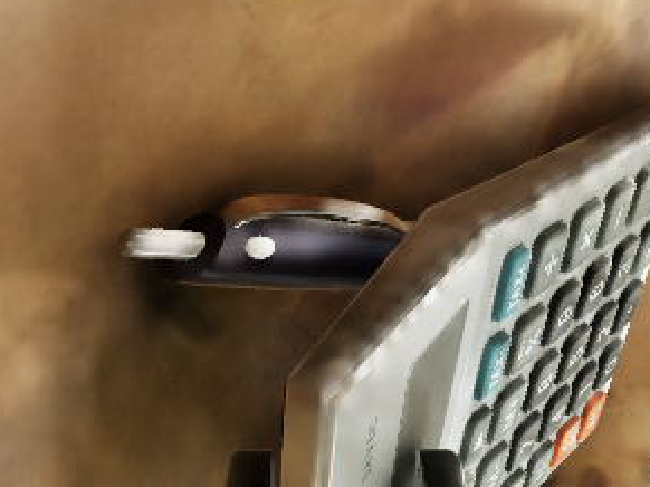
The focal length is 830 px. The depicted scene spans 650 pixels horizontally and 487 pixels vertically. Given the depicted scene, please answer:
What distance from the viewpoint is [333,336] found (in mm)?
107

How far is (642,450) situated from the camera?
25.9cm

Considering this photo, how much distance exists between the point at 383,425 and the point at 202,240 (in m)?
0.037

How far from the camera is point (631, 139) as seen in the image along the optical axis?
0.169 m

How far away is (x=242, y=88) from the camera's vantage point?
4.70 inches

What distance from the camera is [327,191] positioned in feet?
0.499

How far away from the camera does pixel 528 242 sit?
5.67 inches

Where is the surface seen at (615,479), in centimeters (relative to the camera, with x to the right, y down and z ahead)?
(9.0, 7.3, 25.8)

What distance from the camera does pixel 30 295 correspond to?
105 millimetres

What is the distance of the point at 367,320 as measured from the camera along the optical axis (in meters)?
0.109

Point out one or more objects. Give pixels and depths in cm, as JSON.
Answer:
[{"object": "dark blue pen", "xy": [295, 255], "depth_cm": 13.2}, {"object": "calculator", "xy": [481, 284], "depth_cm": 13.6}]

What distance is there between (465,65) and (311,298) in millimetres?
54

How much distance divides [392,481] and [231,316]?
0.139ft

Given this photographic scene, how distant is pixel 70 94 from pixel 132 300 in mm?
41

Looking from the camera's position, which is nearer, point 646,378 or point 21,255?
point 21,255

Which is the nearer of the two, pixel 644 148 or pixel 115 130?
pixel 115 130

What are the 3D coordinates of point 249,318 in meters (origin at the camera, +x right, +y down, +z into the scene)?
(-0.014, 0.014, 0.154)

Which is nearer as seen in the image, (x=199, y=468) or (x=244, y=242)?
(x=244, y=242)
